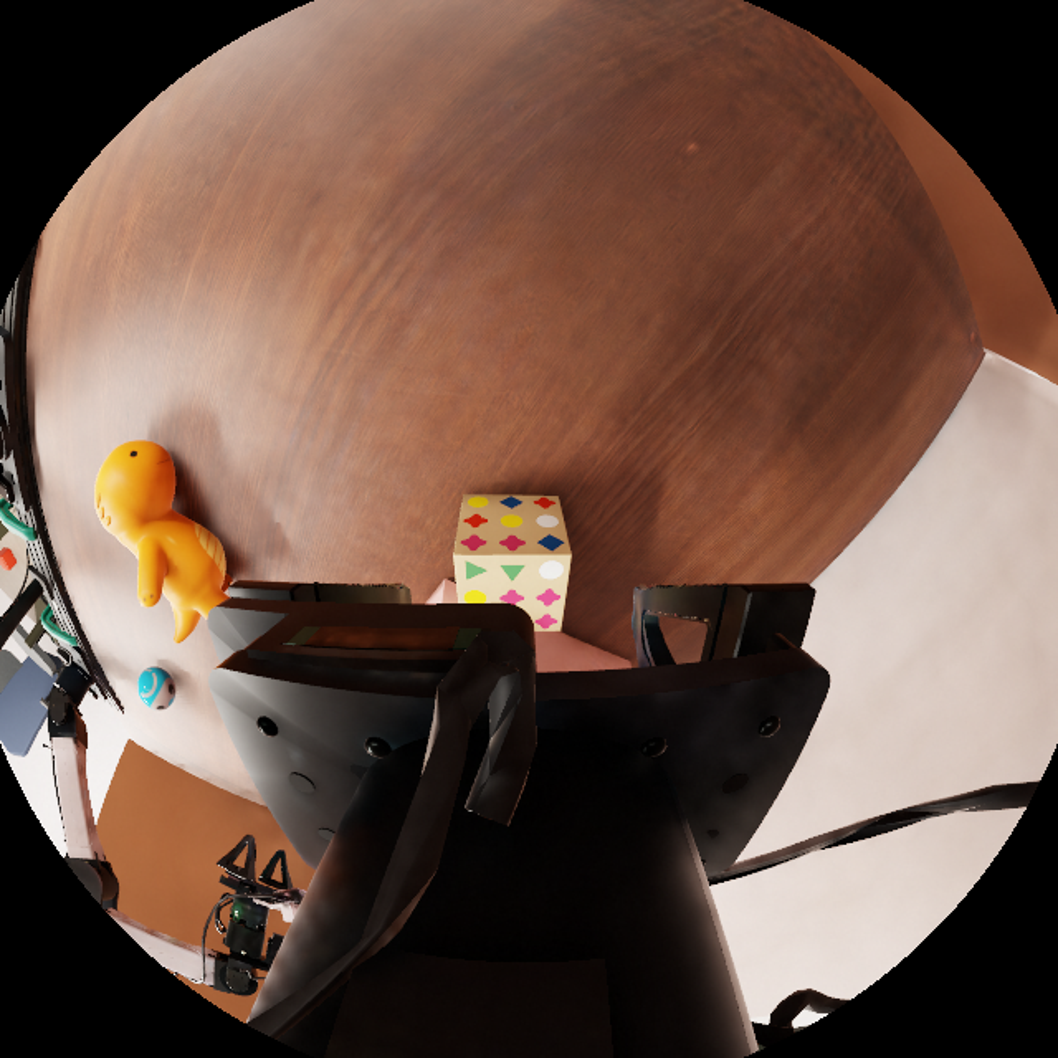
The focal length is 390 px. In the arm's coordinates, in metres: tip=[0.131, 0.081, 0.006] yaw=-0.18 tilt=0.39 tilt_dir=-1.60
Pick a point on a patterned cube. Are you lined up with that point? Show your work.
Patterned cube: pixel (513, 566)
Spot straight below the gripper: (514, 489)
Error right in the picture ≈ -0.002 m
Error up in the picture ≈ -0.010 m
Picture right, in the arm's axes = (cos(yaw), sin(yaw)) = (cos(-0.18), sin(-0.18)) = (0.984, -0.179)
Picture up, in the arm's axes = (-sin(yaw), cos(yaw)) = (0.179, 0.984)
Move = error right × picture right + error up × picture up = -0.002 × (0.984, -0.179) + (-0.010) × (0.179, 0.984) = (-0.004, -0.009) m
Goal = tip + move = (0.131, 0.081) + (-0.004, -0.009) = (0.127, 0.072) m
Distance to move = √((-0.004)² + (-0.009)²) = 0.010 m
Lined up (within 0.02 m)? 0.010 < 0.02, so yes
